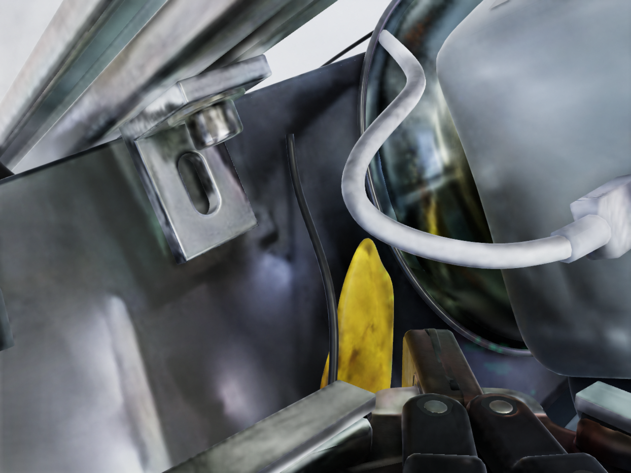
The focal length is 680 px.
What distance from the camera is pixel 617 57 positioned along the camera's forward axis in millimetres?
132

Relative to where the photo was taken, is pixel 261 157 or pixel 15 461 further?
pixel 261 157

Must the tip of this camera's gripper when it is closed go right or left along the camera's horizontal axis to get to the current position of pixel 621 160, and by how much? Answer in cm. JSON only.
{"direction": "right", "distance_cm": 3.5}

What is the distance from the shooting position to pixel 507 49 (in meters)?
0.150

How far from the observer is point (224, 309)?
0.175 meters

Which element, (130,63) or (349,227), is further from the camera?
(349,227)

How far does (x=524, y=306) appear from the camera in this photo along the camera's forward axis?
0.170m

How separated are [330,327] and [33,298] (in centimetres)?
7.0

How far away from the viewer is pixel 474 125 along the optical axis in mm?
164

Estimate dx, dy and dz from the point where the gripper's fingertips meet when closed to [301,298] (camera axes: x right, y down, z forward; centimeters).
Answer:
(-3.2, -1.5, 1.9)

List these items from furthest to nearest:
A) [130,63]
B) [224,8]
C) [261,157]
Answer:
[261,157]
[130,63]
[224,8]

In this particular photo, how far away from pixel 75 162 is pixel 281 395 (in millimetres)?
79

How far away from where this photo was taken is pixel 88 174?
0.527 ft

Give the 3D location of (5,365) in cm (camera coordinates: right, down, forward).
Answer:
(-6.7, 2.8, 14.5)

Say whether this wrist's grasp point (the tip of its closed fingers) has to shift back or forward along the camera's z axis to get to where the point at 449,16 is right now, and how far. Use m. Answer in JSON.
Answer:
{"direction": "forward", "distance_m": 0.034}

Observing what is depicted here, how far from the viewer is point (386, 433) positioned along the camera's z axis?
0.124 m

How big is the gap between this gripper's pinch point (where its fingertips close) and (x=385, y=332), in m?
0.023

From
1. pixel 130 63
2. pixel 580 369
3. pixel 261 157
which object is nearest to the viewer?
pixel 130 63

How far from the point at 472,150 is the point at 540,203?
0.022 metres

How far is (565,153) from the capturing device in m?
0.148

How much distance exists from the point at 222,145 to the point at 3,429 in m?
0.083

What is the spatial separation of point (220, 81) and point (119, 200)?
0.142 ft

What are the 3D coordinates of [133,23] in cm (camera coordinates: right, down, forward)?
(-4.1, -4.8, 15.2)

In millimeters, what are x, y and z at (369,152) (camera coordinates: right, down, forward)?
(11, -17, 139)

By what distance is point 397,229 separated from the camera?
0.410ft
